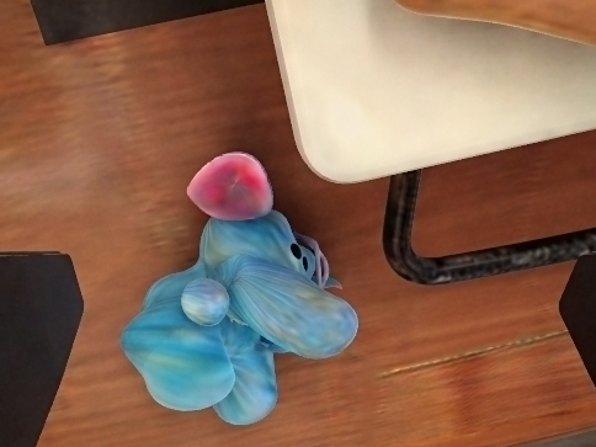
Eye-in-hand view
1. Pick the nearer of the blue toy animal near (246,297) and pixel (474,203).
blue toy animal near (246,297)
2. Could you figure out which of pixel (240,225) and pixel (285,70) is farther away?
pixel (240,225)
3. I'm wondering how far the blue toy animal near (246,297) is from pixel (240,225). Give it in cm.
2.3
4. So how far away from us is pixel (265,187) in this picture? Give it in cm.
18.3
